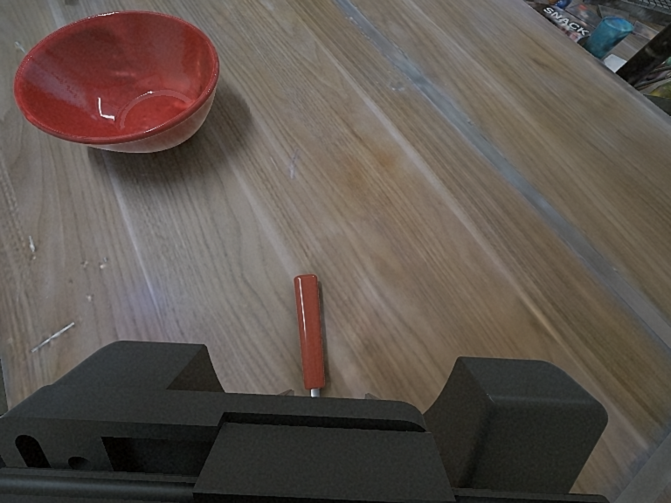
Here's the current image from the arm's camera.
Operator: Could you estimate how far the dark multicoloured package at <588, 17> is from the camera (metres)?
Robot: roughly 0.569 metres
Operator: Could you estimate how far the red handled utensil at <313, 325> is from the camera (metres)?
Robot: roughly 0.188 metres
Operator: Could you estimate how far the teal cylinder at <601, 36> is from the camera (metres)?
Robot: roughly 0.499 metres
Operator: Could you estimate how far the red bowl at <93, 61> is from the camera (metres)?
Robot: roughly 0.241 metres
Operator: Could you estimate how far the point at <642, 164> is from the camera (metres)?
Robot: roughly 0.285 metres
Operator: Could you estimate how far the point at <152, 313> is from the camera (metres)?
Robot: roughly 0.197 metres
